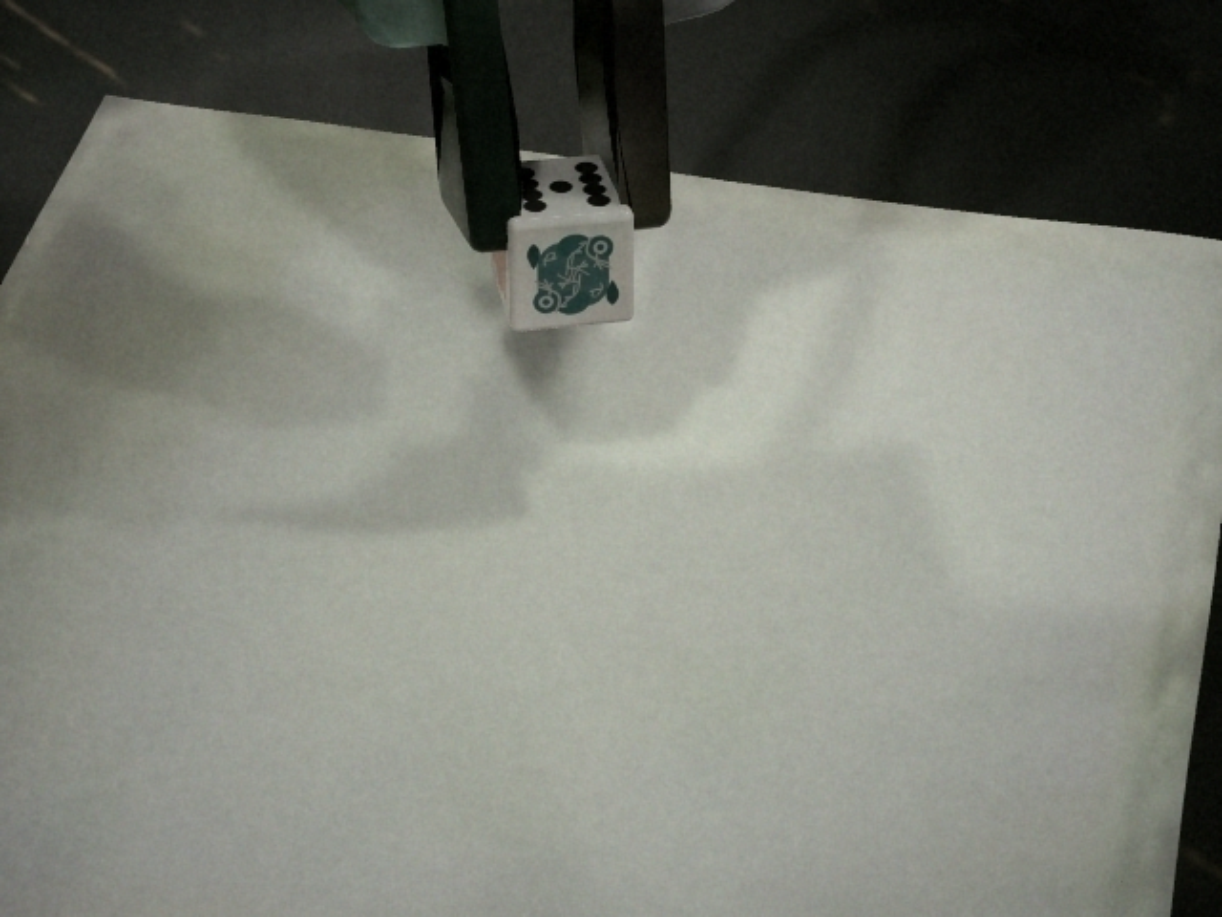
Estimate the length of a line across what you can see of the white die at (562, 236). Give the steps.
Actual span: about 2.1 cm
Endpoints: (562, 159), (562, 326)
Span in pixels = 326 - 159 = 167 px
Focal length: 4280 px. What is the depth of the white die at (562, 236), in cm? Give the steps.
Depth = focal length * actual span / span in pixels = 4280 * 2.1 / 167 = 53.8 cm
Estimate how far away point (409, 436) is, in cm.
55.3
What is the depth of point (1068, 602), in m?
0.531
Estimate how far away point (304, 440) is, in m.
0.552
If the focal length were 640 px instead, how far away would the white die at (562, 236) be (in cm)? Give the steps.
Depth = focal length * actual span / span in pixels = 640 * 2.1 / 167 = 8.0 cm
